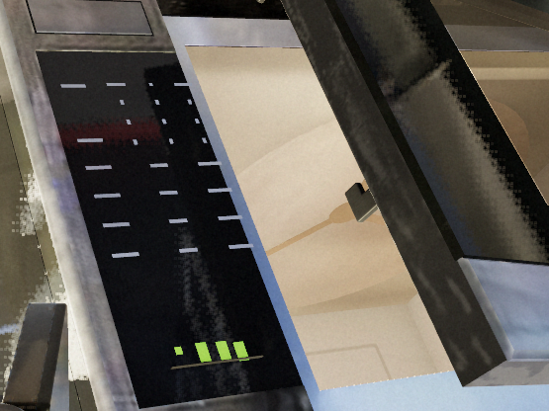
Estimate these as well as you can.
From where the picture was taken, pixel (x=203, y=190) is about 20 in away.
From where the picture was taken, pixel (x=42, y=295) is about 18 in away.
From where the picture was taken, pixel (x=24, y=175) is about 19 in away.
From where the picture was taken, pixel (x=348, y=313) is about 42 in away.
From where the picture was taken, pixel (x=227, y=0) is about 26 in away.
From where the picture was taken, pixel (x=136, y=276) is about 18 in away.
